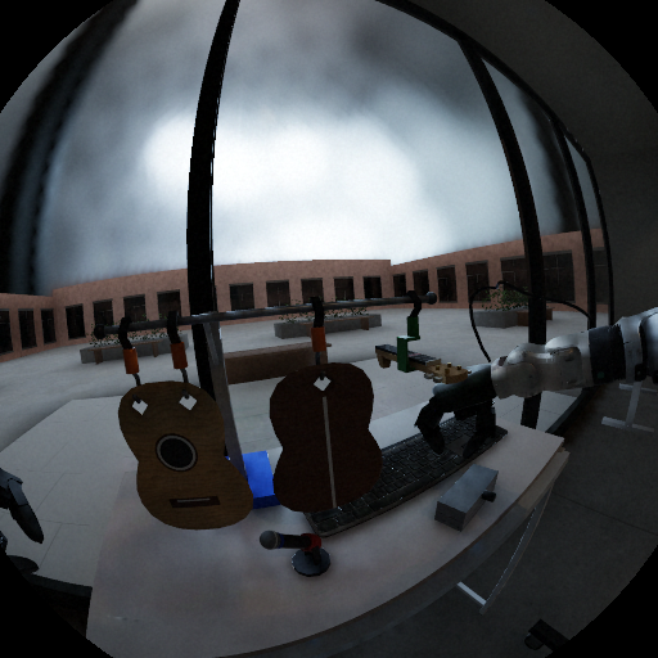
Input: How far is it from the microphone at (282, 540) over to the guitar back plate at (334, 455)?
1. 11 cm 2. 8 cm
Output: 1
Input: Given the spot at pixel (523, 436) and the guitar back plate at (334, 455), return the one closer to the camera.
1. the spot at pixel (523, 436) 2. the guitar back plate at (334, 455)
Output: 2
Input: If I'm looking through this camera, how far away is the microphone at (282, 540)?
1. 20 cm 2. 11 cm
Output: 1
